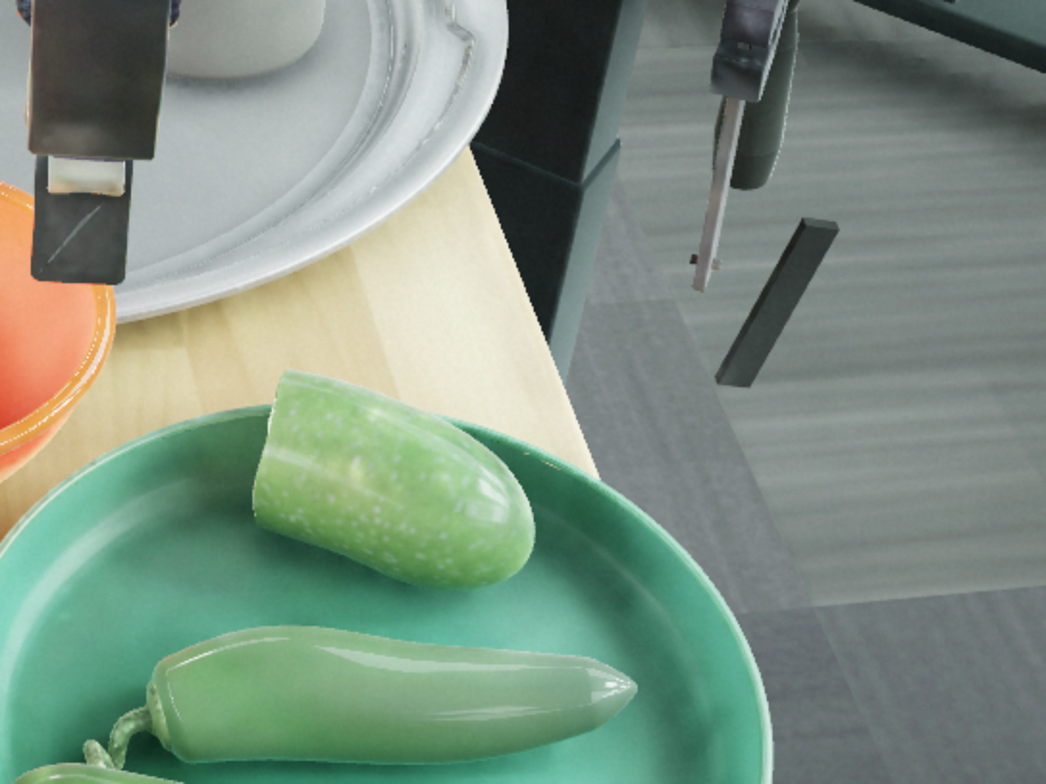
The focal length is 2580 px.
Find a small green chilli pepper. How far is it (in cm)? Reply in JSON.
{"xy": [237, 698], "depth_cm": 57.0}
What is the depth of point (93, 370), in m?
0.607
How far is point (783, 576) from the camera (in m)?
1.705
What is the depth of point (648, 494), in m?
1.750
